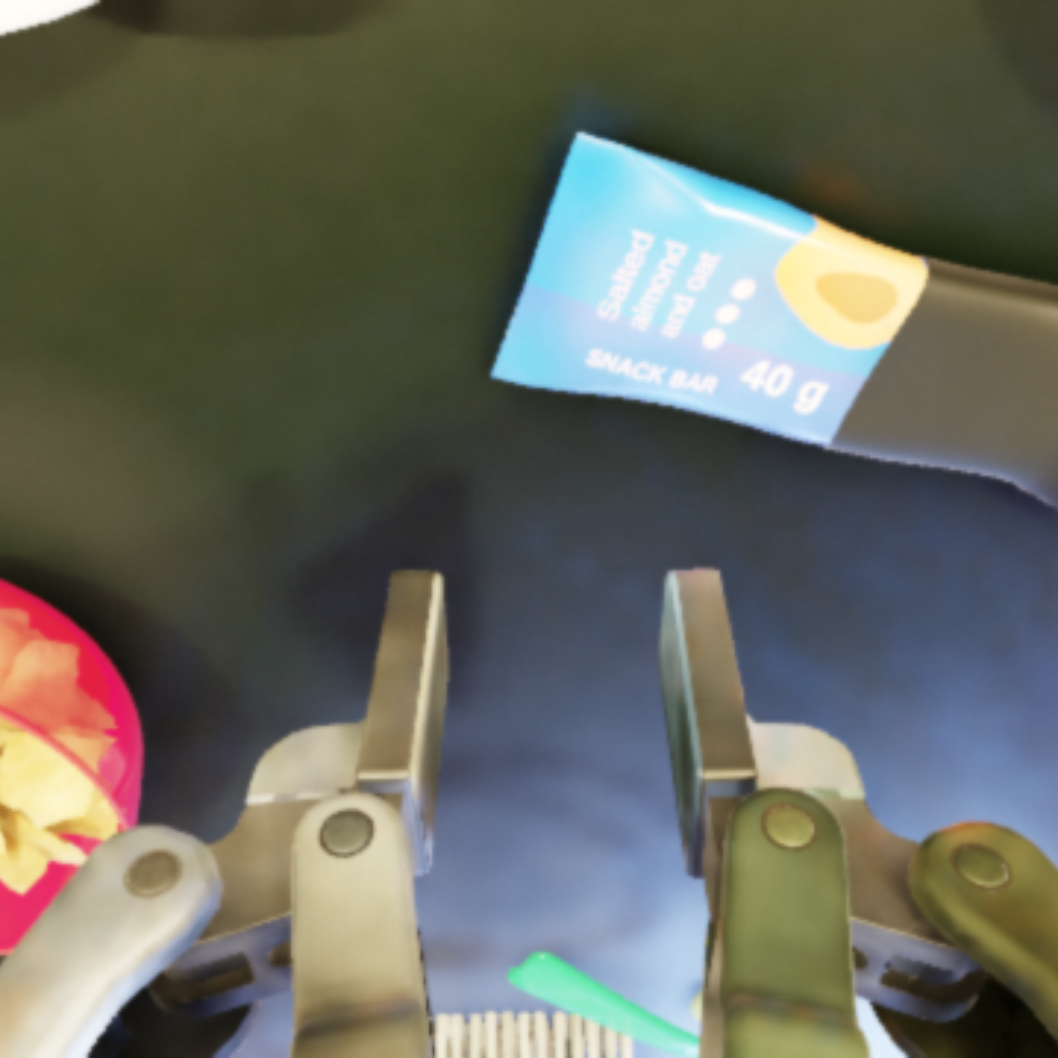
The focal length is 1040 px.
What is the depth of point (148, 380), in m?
0.215
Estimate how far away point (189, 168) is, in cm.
18.6
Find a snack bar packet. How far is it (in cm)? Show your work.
Pixel: (1015, 389)
Edges: (858, 455), (920, 255)
Size in pixels = √((920 - 858)² + (455 - 255)²) = 209 px
Actual size ≈ 4.1 cm
Distance from the camera = focal length · actual size / size in pixels = 1040 · 4.1 / 209 = 20.4 cm
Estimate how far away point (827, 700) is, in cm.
28.5
